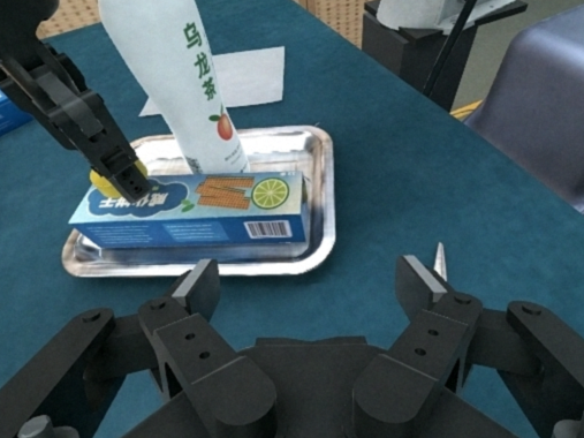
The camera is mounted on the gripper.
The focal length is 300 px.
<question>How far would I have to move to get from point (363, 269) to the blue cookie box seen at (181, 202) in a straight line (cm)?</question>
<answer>Best guess: 17.0cm.</answer>
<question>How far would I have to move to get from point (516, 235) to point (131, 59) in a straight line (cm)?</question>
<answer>Best guess: 33.3cm.</answer>
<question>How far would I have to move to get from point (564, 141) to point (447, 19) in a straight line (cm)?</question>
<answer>Best guess: 25.3cm.</answer>
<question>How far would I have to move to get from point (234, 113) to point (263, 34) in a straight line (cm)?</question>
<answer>Best guess: 23.7cm.</answer>
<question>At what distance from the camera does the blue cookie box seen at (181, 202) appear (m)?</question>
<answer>Somewhere near 0.270m.</answer>
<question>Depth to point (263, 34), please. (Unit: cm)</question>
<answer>It's about 55.7cm away.</answer>
